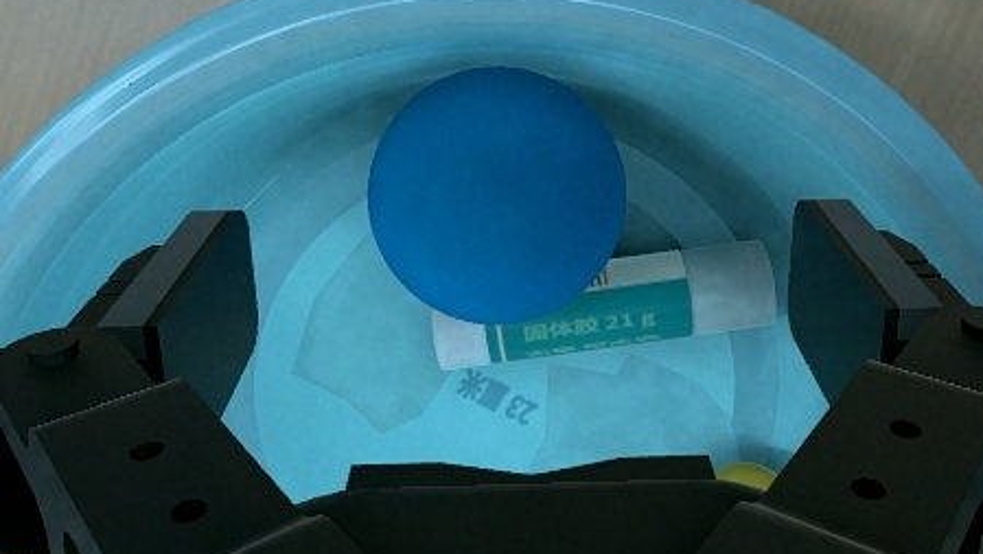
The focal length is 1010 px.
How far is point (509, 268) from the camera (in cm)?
21.8
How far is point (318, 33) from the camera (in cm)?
18.1
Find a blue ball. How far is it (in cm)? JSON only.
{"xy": [471, 222], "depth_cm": 21.4}
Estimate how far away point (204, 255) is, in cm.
12.6
